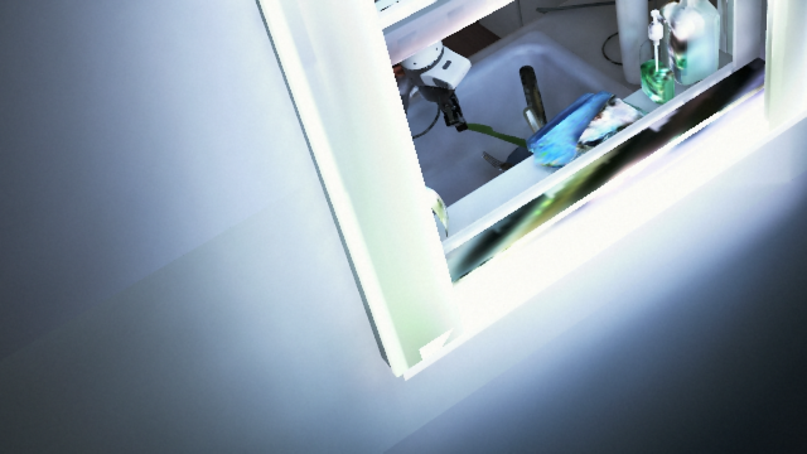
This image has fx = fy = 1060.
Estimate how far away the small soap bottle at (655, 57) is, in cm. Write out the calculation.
True size: about 5.6 cm
Opposite edges: (639, 58), (673, 56)
Size in the image = sqrt((673 - 639)^2 + (58 - 56)^2) = 34 px
Depth = focal length * true size / size in the image = 1060 * 5.6 / 34 = 174.6 cm
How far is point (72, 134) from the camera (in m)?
1.02
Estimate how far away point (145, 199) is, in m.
1.11
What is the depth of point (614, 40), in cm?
225.8
